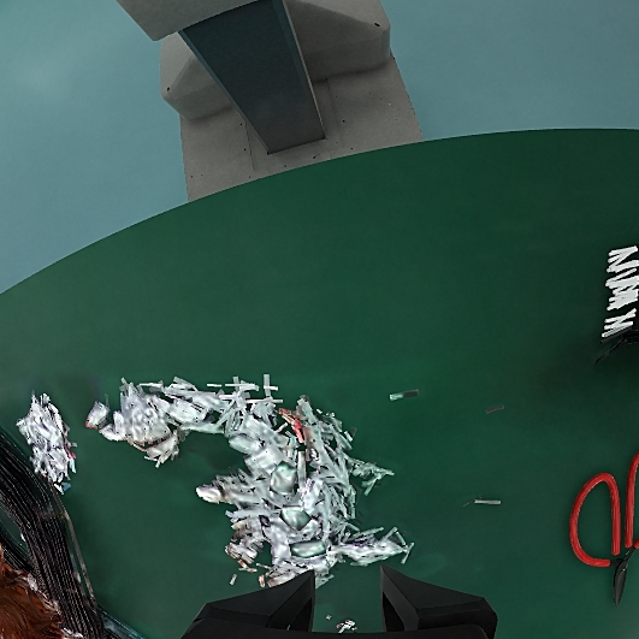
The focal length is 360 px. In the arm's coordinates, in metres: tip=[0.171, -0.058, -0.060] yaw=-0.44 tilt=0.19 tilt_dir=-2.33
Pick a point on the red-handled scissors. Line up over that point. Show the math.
Red-handled scissors: at (605, 477)
Going straight down, the gripper lands at: (352, 532)
Error right in the image ≈ 0.142 m
Error up in the image ≈ 0.025 m
Image right, in the arm's axes = (cos(yaw), sin(yaw)) = (cos(-0.44), sin(-0.44)) = (0.905, -0.426)
Image up, in the arm's axes = (-sin(yaw), cos(yaw)) = (0.426, 0.905)
Move = error right × image right + error up × image up = 0.142 × (0.905, -0.426) + 0.025 × (0.426, 0.905) = (0.139, -0.038) m
Target = tip + move = (0.171, -0.058) + (0.139, -0.038) = (0.310, -0.096) m
Length of the move = √(0.139² + (-0.038)²) = 0.144 m
Lined up to begin with (within 0.02 m)? 0.144 ≥ 0.02, so no
